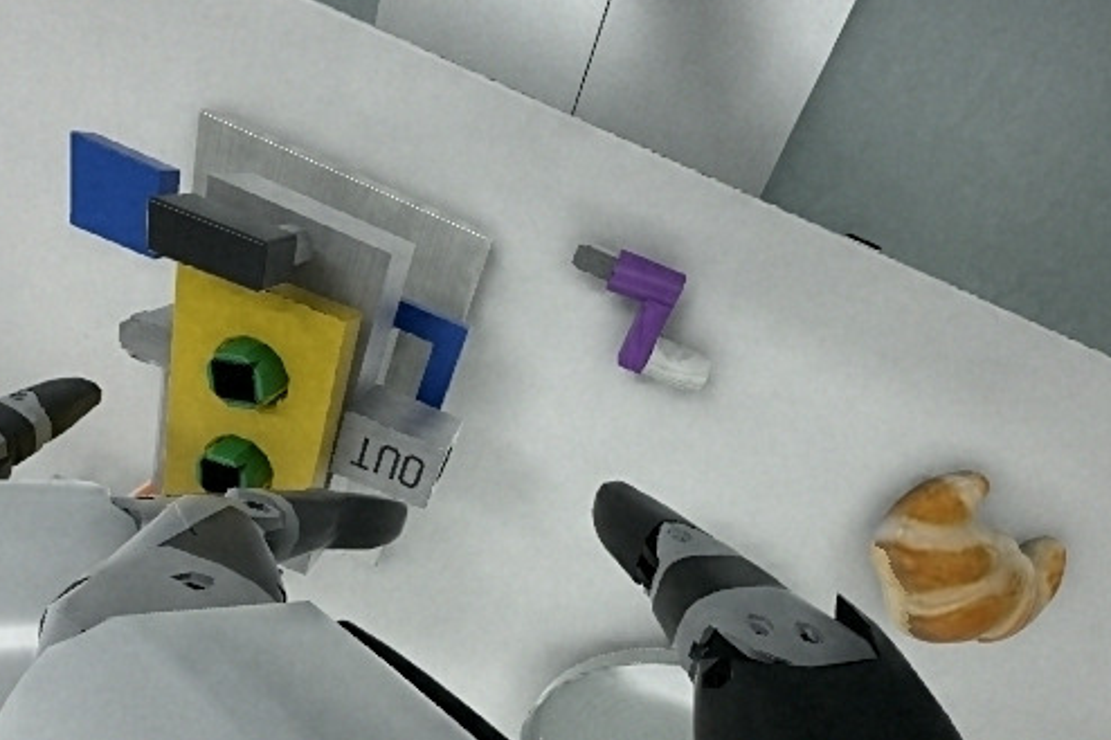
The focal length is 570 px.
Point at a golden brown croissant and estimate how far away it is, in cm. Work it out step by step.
Position in the image: (1004, 579)
Opposite edges: (890, 507), (1026, 627)
Apparent span = √((1026 - 890)² + (627 - 507)²) = 181 px
Real span ≈ 9.3 cm
Depth = focal length · real span / apparent span = 570 · 9.3 / 181 = 29.3 cm
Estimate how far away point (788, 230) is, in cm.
25.9
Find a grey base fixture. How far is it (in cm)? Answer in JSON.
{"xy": [426, 289], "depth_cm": 27.7}
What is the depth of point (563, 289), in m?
0.282
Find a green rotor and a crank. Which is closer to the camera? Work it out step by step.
Green rotor: at (237, 374), depth ≈ 20.4 cm
Crank: at (678, 361), depth ≈ 27.3 cm
Depths: 20.4 < 27.3
Closer: green rotor
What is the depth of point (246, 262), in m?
0.163
